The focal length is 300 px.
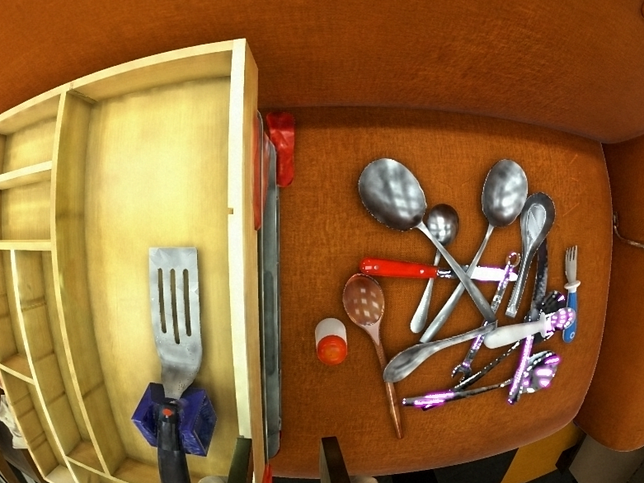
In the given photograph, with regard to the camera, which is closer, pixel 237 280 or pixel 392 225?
pixel 237 280

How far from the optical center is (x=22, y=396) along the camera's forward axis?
0.186 metres

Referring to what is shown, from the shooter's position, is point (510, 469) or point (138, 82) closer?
point (138, 82)

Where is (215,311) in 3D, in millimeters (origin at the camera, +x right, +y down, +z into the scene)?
(-74, 49, 197)

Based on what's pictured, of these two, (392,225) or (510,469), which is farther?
(510,469)

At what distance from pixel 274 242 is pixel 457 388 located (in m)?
0.283

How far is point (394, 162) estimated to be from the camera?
298 mm

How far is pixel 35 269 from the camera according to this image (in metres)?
0.182

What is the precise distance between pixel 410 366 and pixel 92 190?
36.9 centimetres

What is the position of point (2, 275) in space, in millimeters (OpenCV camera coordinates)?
(-337, 37, 187)

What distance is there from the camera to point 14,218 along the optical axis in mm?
187

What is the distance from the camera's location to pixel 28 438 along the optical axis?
173 millimetres

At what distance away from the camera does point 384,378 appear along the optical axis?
306 millimetres

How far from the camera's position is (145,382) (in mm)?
200

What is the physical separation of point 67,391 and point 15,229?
0.179 meters

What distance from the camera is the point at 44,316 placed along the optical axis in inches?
7.43

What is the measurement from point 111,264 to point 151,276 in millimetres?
41
